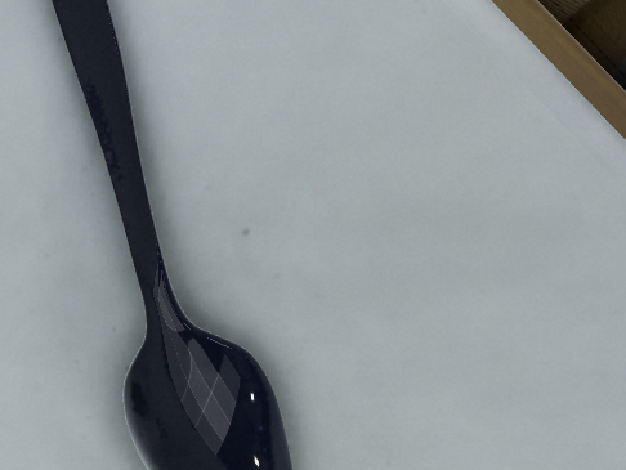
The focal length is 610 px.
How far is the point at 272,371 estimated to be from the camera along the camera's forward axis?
0.21 meters

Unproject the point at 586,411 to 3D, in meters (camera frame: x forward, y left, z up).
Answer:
(0.210, -0.088, -0.059)

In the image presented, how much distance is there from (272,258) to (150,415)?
6.7 centimetres

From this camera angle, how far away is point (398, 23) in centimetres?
20.7

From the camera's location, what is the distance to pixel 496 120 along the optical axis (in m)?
0.21

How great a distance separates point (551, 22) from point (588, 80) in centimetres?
2.5

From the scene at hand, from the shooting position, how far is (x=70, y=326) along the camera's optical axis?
0.702 feet

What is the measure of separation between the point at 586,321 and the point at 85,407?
176mm

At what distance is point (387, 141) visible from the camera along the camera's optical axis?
20.8 centimetres

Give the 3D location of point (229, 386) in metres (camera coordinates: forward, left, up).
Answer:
(0.190, 0.027, -0.049)

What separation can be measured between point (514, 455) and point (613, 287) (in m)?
0.06

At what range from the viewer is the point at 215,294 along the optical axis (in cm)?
21.2

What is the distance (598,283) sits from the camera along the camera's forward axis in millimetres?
208

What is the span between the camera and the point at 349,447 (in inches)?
8.38
